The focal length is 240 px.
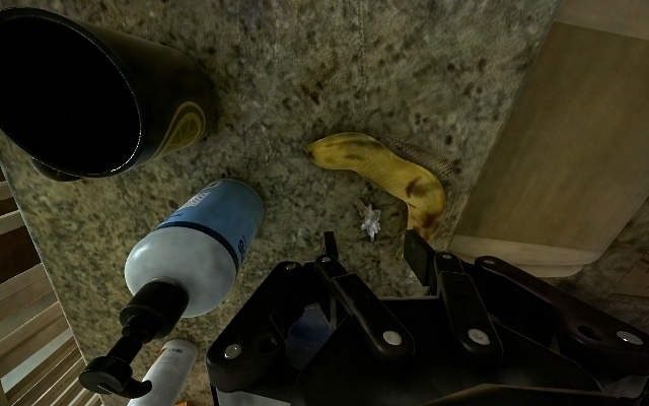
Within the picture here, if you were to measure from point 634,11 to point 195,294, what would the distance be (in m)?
0.52

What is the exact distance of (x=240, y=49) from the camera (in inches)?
7.85

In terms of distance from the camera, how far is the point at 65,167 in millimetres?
141

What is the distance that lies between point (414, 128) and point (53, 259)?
443 millimetres

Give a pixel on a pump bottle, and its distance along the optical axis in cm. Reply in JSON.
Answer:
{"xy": [184, 243], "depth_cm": 14.3}

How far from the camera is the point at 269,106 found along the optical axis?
21.9cm

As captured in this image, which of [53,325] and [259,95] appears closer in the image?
[259,95]

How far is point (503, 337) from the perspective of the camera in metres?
0.08

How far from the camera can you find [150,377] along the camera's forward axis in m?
0.30

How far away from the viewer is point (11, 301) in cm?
34.4

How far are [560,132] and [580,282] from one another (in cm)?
36.2

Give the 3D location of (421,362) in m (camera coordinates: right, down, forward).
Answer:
(0.028, 0.046, 0.068)

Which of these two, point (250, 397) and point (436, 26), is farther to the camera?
point (436, 26)

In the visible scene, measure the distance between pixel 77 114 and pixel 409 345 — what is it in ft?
0.82

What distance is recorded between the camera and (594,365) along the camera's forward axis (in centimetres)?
7.2

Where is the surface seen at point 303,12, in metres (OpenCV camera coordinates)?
(-0.017, -0.153, 0.190)

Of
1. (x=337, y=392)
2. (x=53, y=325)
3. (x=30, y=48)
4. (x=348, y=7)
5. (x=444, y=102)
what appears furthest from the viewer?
(x=53, y=325)

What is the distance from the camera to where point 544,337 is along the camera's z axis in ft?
0.32
